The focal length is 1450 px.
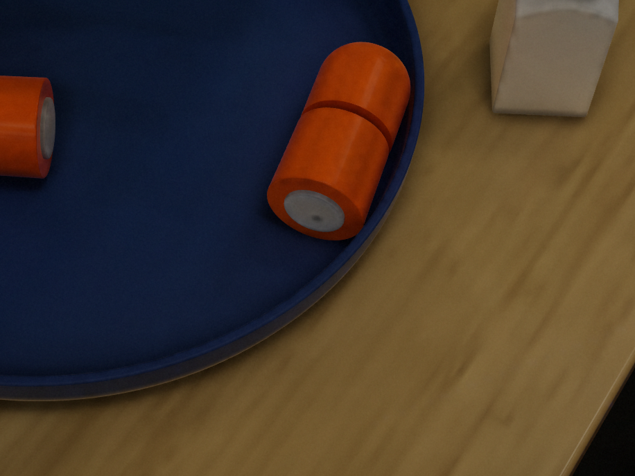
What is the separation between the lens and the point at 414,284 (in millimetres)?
472

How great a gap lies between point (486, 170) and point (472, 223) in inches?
0.90

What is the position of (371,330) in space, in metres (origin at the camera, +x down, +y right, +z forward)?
(0.030, 0.017, 0.462)

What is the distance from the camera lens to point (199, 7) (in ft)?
1.743

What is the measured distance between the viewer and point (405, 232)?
0.483 meters

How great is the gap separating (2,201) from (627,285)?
0.208 meters

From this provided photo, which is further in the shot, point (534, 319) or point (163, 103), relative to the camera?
point (163, 103)

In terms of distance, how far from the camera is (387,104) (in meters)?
0.474

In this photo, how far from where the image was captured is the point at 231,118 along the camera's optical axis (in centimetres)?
50.3

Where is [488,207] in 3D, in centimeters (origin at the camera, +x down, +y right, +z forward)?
(-1.0, 5.8, 49.0)

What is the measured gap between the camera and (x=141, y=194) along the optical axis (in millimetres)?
485

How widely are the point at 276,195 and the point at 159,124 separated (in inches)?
2.42

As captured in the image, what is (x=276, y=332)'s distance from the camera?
0.461 meters

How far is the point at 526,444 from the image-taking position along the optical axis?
442 millimetres

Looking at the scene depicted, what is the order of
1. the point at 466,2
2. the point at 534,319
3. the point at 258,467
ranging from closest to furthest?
the point at 258,467, the point at 534,319, the point at 466,2

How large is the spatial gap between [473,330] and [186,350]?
0.310 feet

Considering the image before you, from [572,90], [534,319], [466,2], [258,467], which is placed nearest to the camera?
[258,467]

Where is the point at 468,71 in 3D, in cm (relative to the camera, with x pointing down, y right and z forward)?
(-6.0, 5.5, 52.2)

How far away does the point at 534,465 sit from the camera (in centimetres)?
43.8

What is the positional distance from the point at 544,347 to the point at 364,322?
0.188ft

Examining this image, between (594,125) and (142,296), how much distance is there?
171mm

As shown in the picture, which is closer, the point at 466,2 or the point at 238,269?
the point at 238,269
